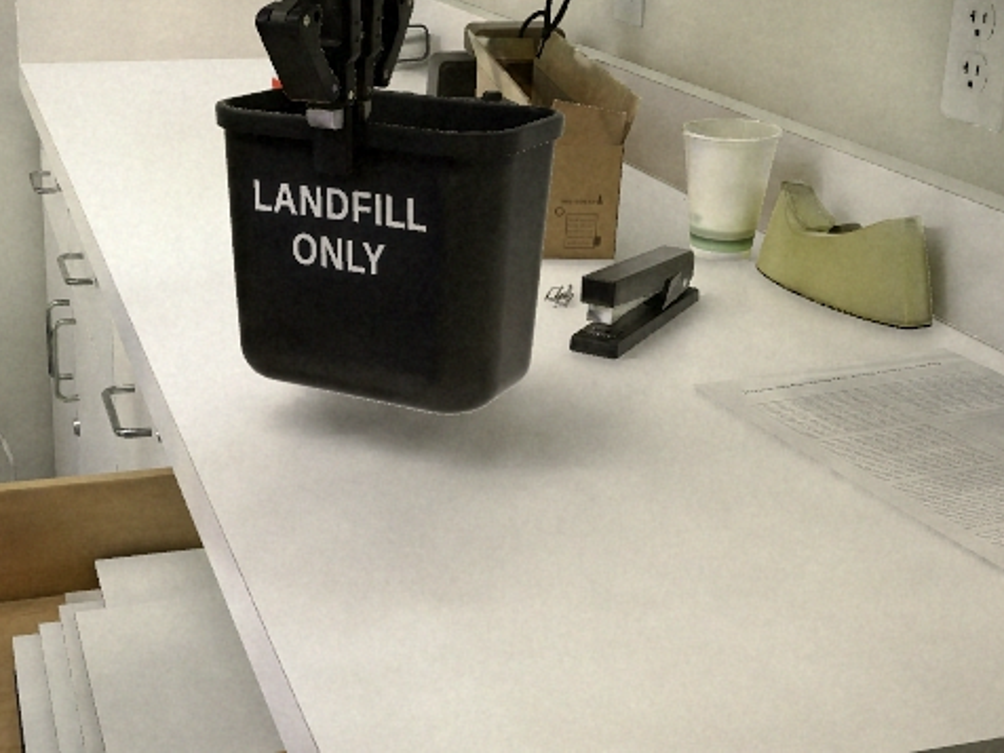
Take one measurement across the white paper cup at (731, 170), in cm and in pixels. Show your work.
Actual size ≈ 13.0 cm
Edges: (731, 118), (731, 261)
Size in pixels = 261 - 118 = 143 px
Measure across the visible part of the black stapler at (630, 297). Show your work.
Actual size ≈ 5.8 cm
Edges: (618, 264), (645, 337)
Size in pixels = √((645 - 618)² + (337 - 264)²) = 78 px
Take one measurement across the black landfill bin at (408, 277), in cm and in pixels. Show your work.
Actual size ≈ 18.2 cm
Edges: (232, 247), (541, 253)
Size in pixels = √((541 - 232)² + (253 - 247)²) = 309 px
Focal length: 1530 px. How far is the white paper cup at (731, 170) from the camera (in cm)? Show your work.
Distance = focal length × actual size / size in pixels = 1530 × 13.0 / 143 = 139.1 cm
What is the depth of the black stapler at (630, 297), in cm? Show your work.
Distance = focal length × actual size / size in pixels = 1530 × 5.8 / 78 = 113.8 cm
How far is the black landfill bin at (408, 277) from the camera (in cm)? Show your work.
Distance = focal length × actual size / size in pixels = 1530 × 18.2 / 309 = 90.1 cm
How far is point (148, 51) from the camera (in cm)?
229.6
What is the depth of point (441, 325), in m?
0.852
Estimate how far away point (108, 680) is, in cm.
90.1
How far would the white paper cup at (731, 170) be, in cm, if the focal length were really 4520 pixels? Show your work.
Distance = focal length × actual size / size in pixels = 4520 × 13.0 / 143 = 410.9 cm
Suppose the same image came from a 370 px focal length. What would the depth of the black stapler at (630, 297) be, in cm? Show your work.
Distance = focal length × actual size / size in pixels = 370 × 5.8 / 78 = 27.5 cm
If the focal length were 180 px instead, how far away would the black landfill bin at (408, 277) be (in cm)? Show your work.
Distance = focal length × actual size / size in pixels = 180 × 18.2 / 309 = 10.6 cm
